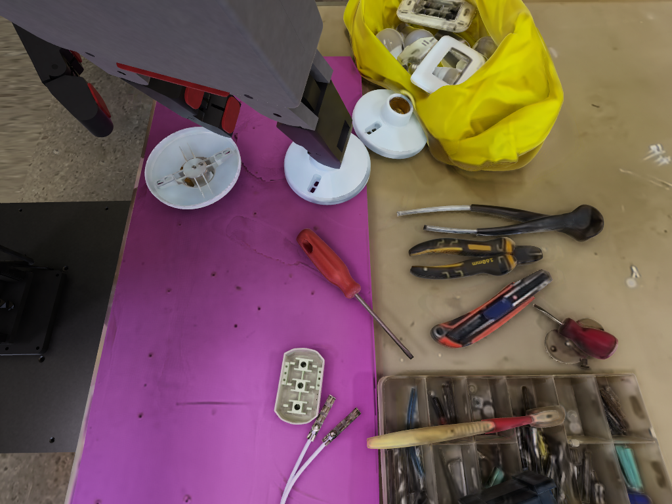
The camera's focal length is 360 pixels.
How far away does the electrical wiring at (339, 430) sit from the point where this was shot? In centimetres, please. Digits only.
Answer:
36.2
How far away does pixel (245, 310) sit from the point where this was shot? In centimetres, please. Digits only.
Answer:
41.2
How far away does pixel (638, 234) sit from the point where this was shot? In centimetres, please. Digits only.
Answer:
46.2
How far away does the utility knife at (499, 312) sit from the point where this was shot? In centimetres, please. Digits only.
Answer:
41.1
